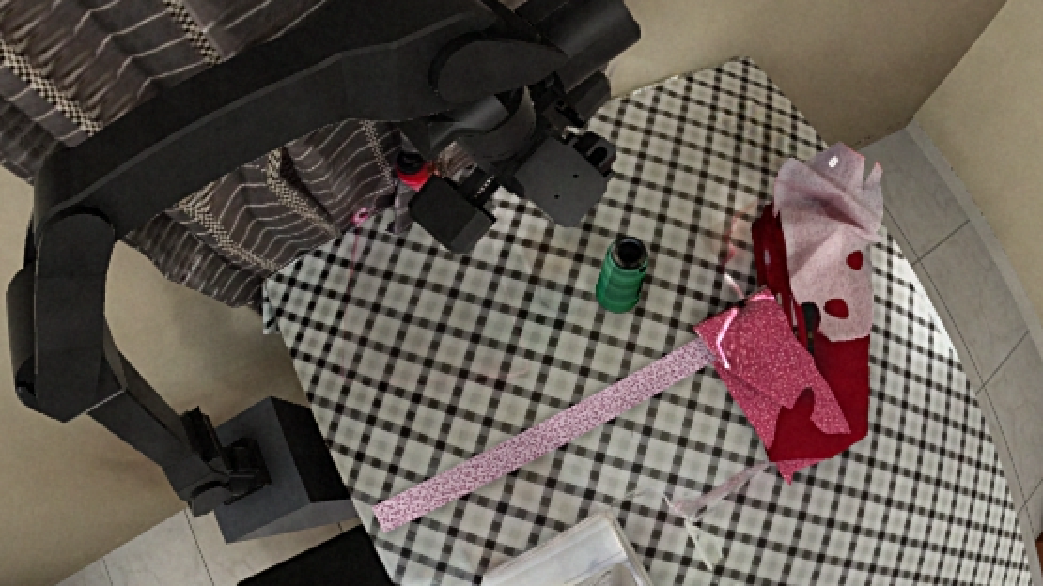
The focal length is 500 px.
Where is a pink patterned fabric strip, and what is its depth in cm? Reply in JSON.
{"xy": [482, 468], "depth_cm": 51.0}
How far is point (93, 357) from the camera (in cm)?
17.5
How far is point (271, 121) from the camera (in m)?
0.172
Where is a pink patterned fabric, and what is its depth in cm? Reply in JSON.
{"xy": [741, 339], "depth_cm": 50.7}
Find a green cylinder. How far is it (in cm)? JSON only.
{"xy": [628, 252], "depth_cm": 46.1}
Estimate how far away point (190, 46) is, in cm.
25.2
